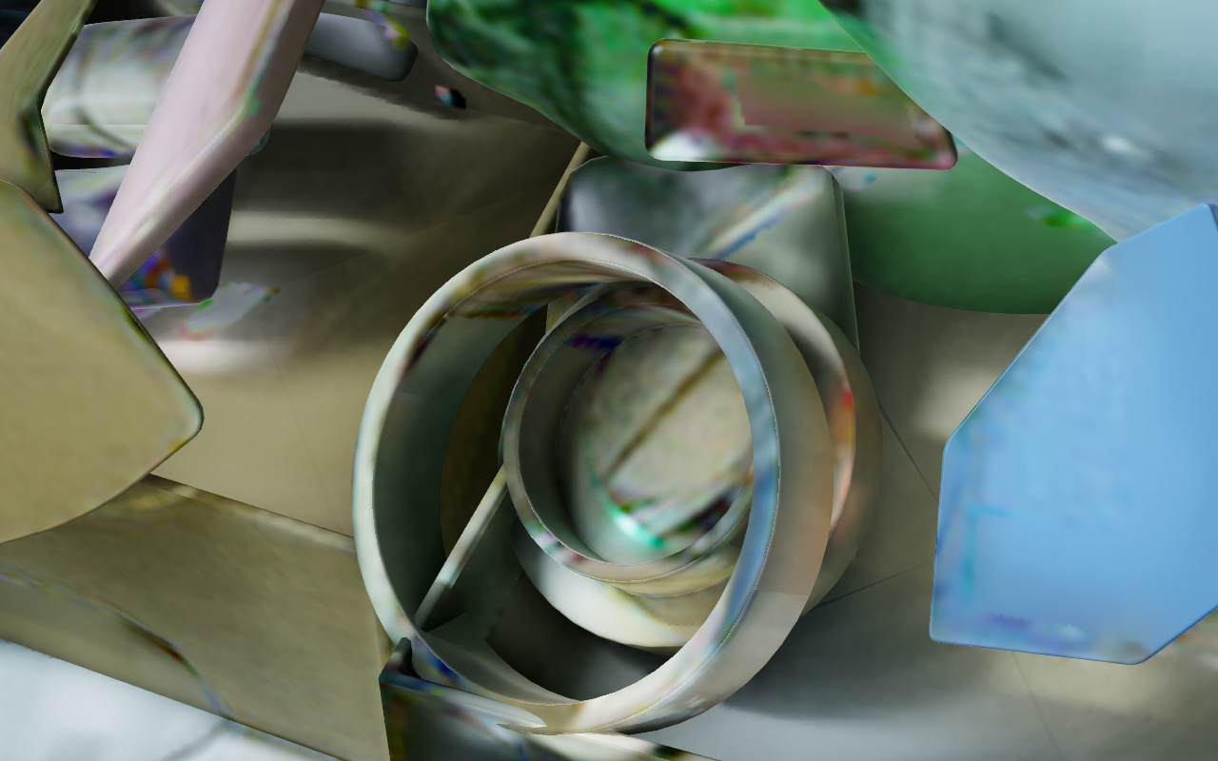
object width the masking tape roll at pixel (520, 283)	7.9 cm
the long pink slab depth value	46.3 cm
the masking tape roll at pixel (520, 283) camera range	41.1 cm
